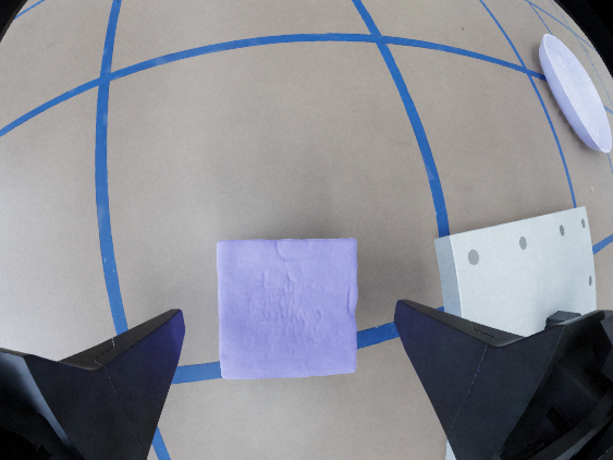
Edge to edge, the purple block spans 2.3 inches.
